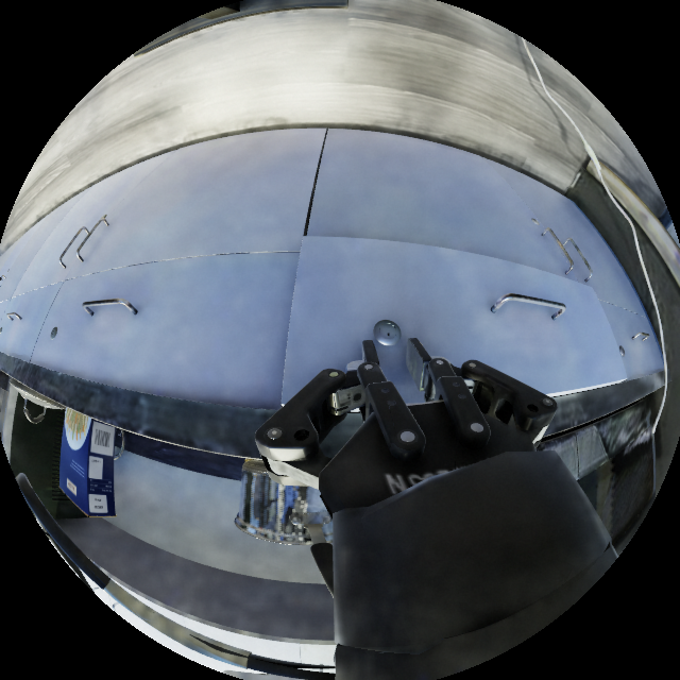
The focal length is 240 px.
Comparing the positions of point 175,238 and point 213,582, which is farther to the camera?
point 213,582

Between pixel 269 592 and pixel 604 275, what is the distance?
1.230 m

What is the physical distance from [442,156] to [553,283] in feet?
1.477

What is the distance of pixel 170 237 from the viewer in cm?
27.0

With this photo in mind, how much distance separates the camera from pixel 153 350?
0.637 ft

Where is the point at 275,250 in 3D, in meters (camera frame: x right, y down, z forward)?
(-0.073, -0.101, 0.256)

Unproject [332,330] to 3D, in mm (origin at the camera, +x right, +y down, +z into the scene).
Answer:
(-6, -7, 187)

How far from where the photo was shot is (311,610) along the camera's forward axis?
34.0 cm

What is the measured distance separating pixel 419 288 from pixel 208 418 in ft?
0.691

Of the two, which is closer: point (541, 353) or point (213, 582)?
point (541, 353)

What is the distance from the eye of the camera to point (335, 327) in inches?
7.40

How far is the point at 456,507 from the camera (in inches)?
1.28

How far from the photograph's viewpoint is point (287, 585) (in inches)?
18.06

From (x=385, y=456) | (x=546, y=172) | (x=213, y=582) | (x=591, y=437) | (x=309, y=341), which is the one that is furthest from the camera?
(x=546, y=172)

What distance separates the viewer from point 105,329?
20.0 centimetres

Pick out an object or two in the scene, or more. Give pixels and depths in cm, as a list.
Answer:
- blue cardboard box (84, 440): 15.6 cm
- cupboard door (102, 204): 36.1 cm

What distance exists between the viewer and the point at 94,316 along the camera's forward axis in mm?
207

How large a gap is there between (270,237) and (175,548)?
39.62 inches
